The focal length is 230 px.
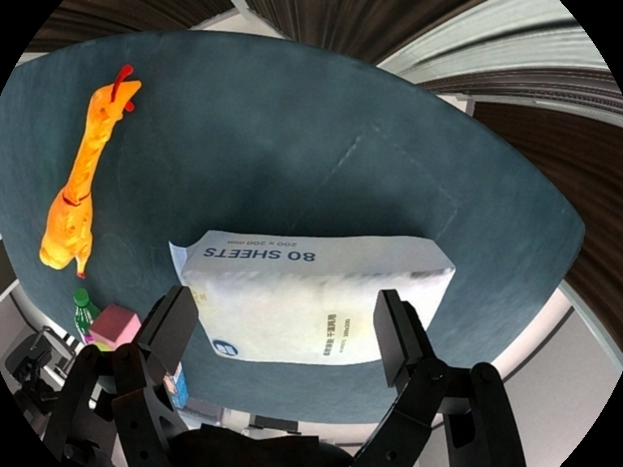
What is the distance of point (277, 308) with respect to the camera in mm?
166

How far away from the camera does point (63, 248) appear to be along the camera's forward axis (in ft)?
0.559

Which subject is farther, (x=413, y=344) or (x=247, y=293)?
(x=247, y=293)

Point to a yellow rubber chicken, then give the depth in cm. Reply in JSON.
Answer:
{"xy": [76, 232], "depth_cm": 17.5}

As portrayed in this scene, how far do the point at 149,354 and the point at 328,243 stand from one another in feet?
0.549

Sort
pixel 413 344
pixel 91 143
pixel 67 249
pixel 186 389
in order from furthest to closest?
pixel 186 389 > pixel 67 249 > pixel 91 143 > pixel 413 344

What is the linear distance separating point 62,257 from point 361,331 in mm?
361

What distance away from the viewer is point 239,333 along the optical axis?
18.1 centimetres

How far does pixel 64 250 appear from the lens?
6.81 inches

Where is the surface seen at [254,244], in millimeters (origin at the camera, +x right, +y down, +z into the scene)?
(-50, 10, 201)

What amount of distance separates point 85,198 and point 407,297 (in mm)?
343

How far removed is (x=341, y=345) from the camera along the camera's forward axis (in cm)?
18.9

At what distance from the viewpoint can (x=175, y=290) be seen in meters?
0.089

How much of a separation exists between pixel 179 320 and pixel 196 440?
57mm

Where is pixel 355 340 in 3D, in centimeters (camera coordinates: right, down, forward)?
(3.9, 9.3, 18.8)

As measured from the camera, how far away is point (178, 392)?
35.0cm

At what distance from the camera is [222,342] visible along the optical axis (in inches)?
7.52

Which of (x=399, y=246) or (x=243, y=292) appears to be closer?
(x=243, y=292)
